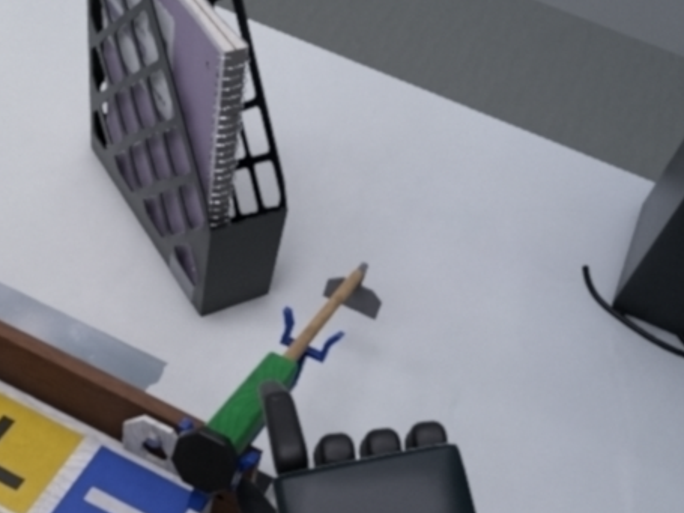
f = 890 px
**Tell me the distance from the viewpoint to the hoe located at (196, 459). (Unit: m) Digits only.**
0.416

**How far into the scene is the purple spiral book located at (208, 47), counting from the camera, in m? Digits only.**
0.621

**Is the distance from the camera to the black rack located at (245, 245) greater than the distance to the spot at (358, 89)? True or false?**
false

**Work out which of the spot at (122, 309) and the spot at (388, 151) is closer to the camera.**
spot at (122, 309)

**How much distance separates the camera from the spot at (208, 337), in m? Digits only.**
0.765

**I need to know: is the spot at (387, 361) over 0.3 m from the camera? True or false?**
true

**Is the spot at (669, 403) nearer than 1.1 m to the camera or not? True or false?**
true

